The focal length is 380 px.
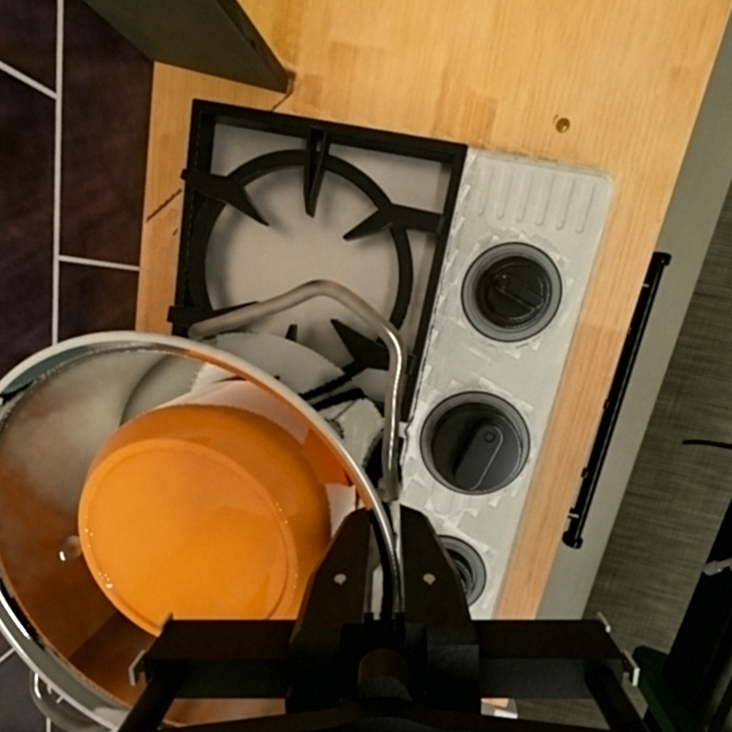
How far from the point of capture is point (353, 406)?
0.128 meters

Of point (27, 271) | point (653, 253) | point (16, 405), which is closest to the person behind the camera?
point (16, 405)

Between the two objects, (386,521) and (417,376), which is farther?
(417,376)

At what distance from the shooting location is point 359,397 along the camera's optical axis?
5.46 inches

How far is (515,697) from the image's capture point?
7.6cm

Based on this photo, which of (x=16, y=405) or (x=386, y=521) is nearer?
(x=386, y=521)

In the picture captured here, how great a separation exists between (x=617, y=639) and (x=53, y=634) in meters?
1.306

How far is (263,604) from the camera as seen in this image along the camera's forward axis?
0.121m

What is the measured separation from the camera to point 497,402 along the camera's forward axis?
199mm

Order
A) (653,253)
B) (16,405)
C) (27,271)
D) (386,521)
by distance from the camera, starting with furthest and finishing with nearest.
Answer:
(653,253), (27,271), (16,405), (386,521)

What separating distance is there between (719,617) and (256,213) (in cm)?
38.0

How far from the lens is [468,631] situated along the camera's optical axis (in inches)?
2.82

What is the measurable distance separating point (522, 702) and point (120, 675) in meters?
1.346

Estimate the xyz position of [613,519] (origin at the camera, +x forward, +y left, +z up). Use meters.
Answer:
(0.296, -0.205, -0.126)

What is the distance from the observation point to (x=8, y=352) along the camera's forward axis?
183 mm

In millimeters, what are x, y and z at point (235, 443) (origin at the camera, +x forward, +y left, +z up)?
(115, 38, -23)

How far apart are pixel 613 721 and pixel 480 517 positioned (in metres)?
0.150

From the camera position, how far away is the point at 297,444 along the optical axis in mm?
125

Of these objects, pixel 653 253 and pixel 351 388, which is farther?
pixel 653 253

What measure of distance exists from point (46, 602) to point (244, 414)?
0.340 ft

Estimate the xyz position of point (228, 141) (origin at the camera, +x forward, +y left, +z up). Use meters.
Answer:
(0.206, 0.071, 0.118)

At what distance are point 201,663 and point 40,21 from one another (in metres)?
0.243

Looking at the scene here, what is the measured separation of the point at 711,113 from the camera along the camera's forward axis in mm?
245
